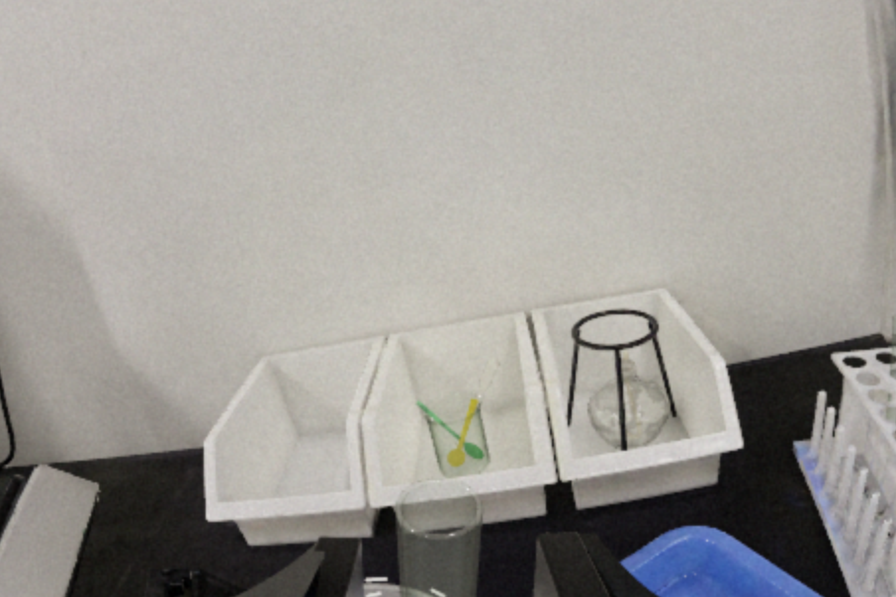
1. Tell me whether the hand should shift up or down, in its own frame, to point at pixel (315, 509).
down
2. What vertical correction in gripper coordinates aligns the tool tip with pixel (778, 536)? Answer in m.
down: 0.141
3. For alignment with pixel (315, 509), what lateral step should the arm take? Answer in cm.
left: 10.9
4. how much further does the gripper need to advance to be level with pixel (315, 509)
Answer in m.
0.344
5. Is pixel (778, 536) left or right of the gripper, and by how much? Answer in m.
right: 0.278
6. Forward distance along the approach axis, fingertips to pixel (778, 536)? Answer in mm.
265
